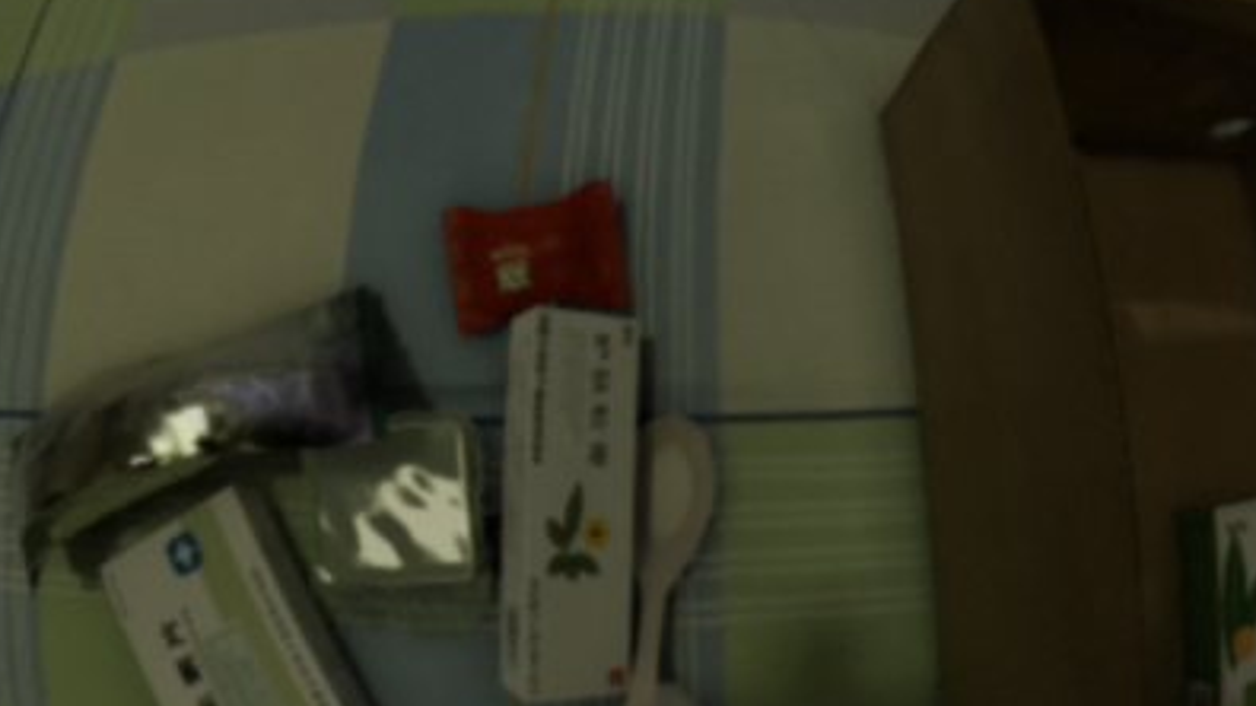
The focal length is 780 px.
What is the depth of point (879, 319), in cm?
29.8
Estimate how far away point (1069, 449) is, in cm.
18.4
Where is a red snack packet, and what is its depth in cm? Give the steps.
Position in the image: (526, 278)
Endpoints: (448, 272), (619, 242)
Size in pixels = √((619 - 448)² + (272 - 242)²) = 174 px
Physical size ≈ 6.4 cm
Depth = focal length · physical size / size in pixels = 780 · 6.4 / 174 = 28.7 cm
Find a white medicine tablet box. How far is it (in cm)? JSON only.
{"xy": [236, 609], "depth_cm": 23.0}
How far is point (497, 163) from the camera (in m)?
0.287
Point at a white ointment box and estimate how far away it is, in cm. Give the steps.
Position in the image: (573, 497)
Endpoints: (563, 699), (573, 312)
Size in pixels = √((573 - 563)² + (699 - 312)²) = 387 px
Physical size ≈ 12.5 cm
Depth = focal length · physical size / size in pixels = 780 · 12.5 / 387 = 25.2 cm
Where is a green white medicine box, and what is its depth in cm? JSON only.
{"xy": [1228, 589], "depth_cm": 26.4}
